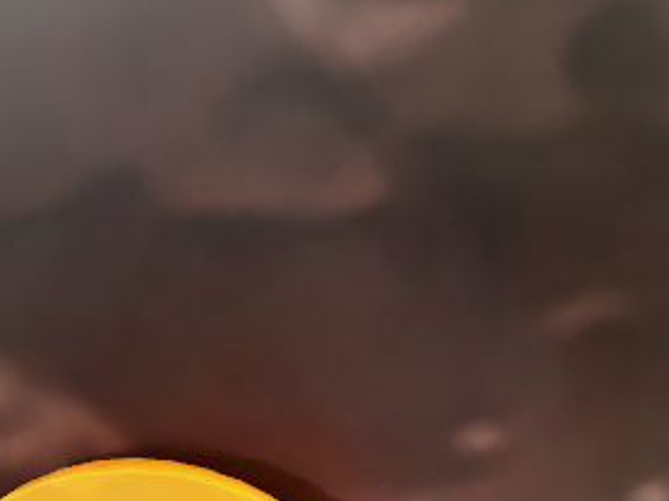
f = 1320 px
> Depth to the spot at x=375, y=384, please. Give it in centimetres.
11.9 cm
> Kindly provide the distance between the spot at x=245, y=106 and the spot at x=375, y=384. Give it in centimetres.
2.8 cm
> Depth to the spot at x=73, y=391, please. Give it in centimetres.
11.7 cm
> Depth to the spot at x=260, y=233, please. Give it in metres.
0.113 m
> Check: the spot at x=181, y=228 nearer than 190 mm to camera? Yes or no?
yes
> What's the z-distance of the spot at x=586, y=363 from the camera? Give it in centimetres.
12.0 cm
